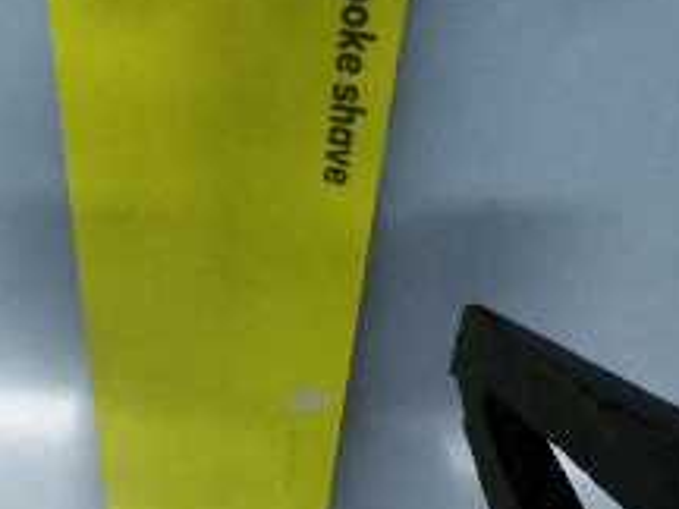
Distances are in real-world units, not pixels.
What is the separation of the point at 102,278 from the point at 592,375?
4.14 inches

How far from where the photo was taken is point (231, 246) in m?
0.129

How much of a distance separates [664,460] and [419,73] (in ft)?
0.255

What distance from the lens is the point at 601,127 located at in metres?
0.134

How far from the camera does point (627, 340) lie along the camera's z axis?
17.9cm

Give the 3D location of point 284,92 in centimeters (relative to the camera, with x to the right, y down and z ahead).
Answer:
(-1.3, -3.7, 10.7)

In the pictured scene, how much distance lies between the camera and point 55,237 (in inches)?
4.68

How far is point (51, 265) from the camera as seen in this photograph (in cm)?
12.4

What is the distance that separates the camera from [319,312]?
0.145 metres

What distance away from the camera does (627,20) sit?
0.118m

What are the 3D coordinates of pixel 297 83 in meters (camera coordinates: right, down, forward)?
(-0.010, -0.038, 0.106)

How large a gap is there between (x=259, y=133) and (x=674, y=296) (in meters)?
0.122

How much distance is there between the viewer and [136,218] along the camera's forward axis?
11.9 centimetres

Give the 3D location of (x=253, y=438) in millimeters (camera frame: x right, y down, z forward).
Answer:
(-32, 54, 173)

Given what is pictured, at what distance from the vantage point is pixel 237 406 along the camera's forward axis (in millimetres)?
164
